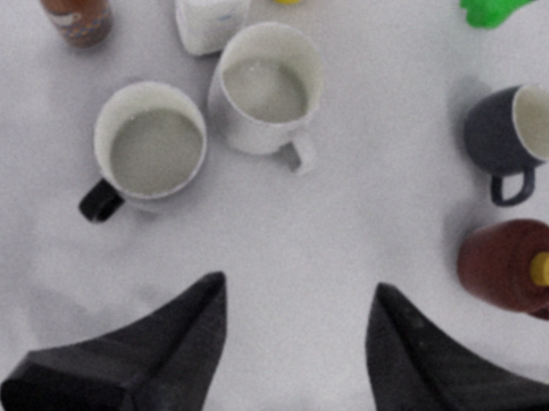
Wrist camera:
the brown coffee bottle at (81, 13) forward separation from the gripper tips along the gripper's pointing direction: 19.8 centimeters.
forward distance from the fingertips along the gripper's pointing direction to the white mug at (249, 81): 27.4 centimeters.
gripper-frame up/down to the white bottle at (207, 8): 11.0 centimeters up.
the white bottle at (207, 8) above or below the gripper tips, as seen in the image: Above.
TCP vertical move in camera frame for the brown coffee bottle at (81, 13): Up.
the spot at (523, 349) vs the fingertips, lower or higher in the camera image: Lower.
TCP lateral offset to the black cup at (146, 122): 13.9 centimeters left.
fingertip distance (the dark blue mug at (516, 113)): 41.1 centimeters.
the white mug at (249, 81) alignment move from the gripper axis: 5.4 centimeters left; 5.0 centimeters up.
